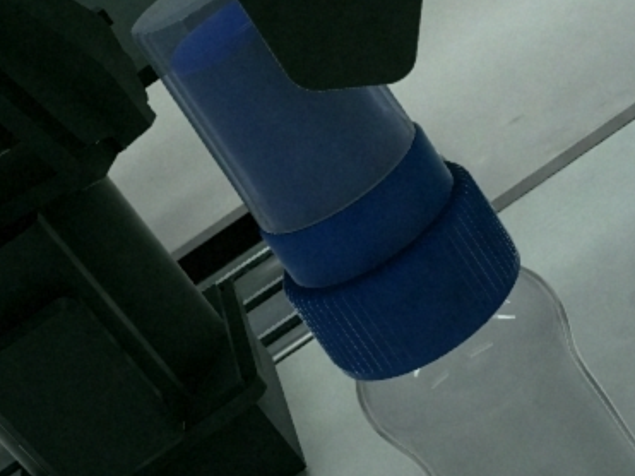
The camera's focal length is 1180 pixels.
Input: Is the distance from the camera to the spot at [264, 339] smaller than the distance from the camera to the spot at [148, 67]?
1. No 2. Yes
Output: 2
Input: Distance from the spot at [103, 12] to the spot at [12, 130]?
1. 2924 millimetres 2. 807 millimetres 3. 1536 millimetres
Output: 3
Input: Let me know whether the spot at [12, 130] is farther from the camera than 400 millimetres.
1. No 2. Yes
Output: 1
Input: Find how much deeper the spot at [428, 333] is than the spot at [343, 48] in this image.
1. 171 millimetres 2. 37 millimetres 3. 368 millimetres 4. 80 millimetres
Output: 2
